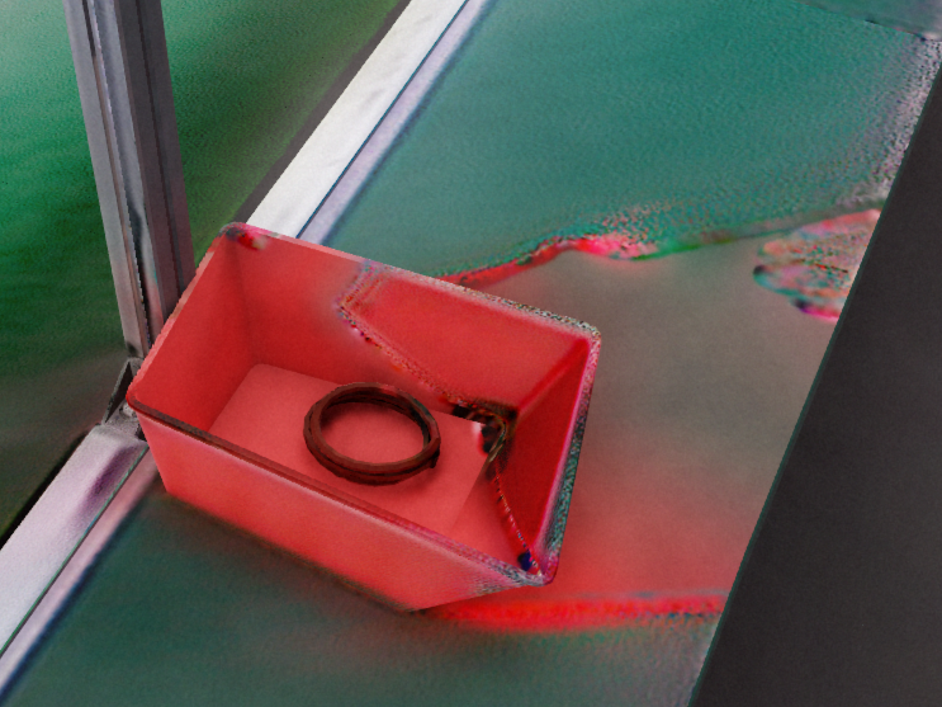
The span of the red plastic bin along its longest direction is 25.5 cm.
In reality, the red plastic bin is 18.2 cm wide.
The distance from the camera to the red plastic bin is 96.0 cm.
